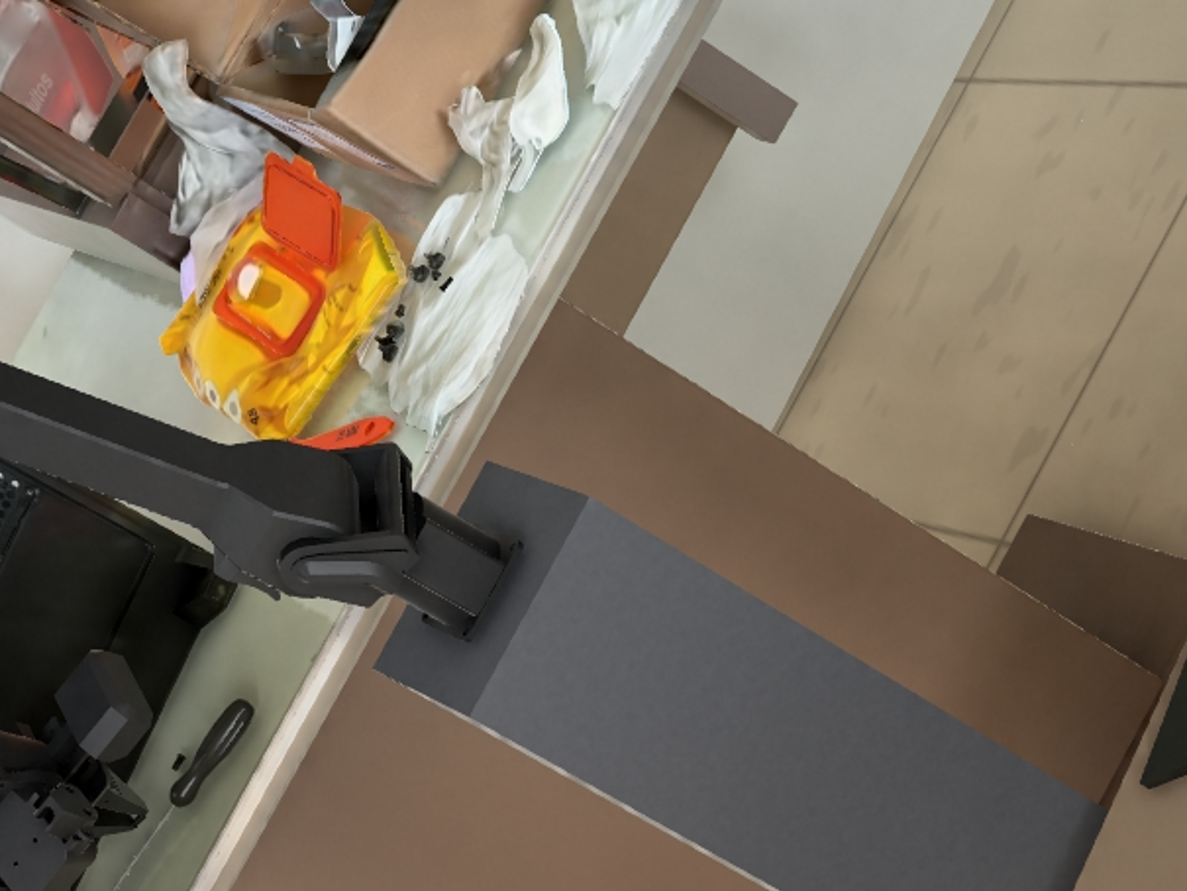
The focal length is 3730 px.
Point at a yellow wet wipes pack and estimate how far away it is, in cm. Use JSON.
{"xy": [248, 350], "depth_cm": 247.1}
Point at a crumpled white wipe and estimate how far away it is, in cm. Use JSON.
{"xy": [544, 93], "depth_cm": 232.7}
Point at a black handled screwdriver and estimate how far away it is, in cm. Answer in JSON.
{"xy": [185, 789], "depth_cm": 228.4}
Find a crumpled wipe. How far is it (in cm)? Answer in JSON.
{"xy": [489, 140], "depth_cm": 236.7}
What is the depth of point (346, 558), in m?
2.058
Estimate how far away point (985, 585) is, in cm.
282.3
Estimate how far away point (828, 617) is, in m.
2.767
